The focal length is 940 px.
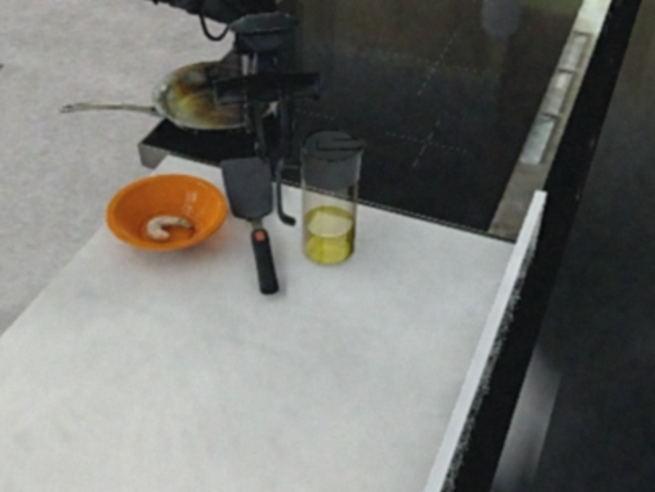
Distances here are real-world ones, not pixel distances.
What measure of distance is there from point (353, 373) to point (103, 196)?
5.817 ft

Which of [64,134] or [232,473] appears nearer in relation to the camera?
[232,473]

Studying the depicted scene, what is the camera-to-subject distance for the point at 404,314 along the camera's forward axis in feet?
4.087

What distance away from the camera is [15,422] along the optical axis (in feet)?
3.598

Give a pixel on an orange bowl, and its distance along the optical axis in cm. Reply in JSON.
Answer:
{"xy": [164, 192], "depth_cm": 139.5}

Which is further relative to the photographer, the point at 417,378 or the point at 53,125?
the point at 53,125

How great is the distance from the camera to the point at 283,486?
1.039 metres

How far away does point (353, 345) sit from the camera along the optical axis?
3.941ft

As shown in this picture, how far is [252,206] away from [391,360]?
1.161 ft

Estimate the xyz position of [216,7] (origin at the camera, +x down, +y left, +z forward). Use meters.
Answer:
(-0.320, 0.149, 1.254)

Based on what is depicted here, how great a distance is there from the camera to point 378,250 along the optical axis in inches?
52.84

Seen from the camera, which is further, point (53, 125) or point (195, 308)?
point (53, 125)

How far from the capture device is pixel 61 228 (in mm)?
2657

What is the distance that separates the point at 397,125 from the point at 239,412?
0.657 meters

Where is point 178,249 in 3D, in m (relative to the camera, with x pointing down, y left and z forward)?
(0.005, 0.212, 1.335)

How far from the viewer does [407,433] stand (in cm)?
109.7

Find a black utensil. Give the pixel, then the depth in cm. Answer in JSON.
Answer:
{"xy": [255, 175], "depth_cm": 142.9}

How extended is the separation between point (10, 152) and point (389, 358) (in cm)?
209.1

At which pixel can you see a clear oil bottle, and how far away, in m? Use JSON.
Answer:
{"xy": [340, 206], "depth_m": 1.243}

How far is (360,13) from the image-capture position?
1.891m
